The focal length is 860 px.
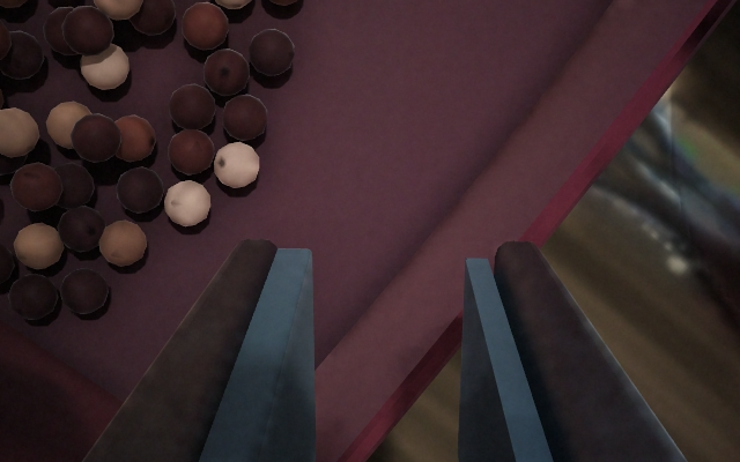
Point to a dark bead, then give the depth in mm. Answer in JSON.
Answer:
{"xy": [139, 191], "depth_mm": 142}

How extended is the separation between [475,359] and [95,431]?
8.8 centimetres

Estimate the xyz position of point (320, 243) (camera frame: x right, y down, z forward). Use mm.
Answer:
(-9, 2, 155)

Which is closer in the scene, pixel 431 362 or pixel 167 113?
pixel 431 362

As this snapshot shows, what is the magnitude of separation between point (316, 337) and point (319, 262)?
0.045 feet

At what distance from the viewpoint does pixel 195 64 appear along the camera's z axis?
14.9 cm

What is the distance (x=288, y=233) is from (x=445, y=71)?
0.133 ft

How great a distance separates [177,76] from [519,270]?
0.096m

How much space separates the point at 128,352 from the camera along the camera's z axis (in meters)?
0.153

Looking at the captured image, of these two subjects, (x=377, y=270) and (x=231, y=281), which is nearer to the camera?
(x=231, y=281)

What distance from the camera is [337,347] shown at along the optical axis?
0.510 ft

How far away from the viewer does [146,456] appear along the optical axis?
44 millimetres

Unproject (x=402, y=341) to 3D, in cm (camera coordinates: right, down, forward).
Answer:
(0.5, 1.5, 11.9)

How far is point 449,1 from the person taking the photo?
15.3cm

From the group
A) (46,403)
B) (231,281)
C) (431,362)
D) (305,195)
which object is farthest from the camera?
(305,195)

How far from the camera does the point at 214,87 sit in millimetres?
144

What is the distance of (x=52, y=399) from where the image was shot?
0.135 metres

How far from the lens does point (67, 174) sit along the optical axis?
0.141 metres
